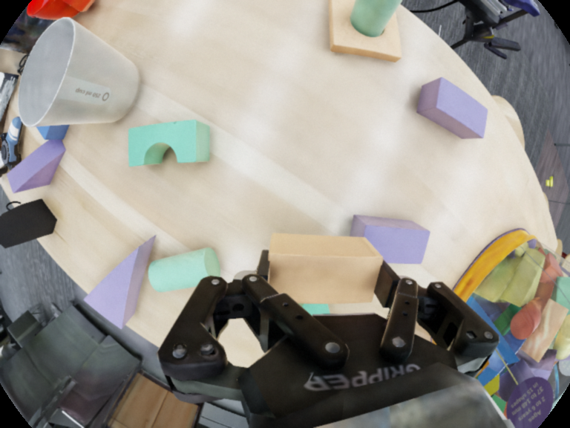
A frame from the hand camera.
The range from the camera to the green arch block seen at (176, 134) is 18 centimetres.
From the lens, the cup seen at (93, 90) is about 12 centimetres away.
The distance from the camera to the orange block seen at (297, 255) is 14 centimetres.
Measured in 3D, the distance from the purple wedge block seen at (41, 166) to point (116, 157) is 14 centimetres.
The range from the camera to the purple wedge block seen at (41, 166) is 18 centimetres.
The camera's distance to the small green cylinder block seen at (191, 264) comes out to 21 centimetres.
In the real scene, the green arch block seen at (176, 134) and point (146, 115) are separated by 8 centimetres, point to point.
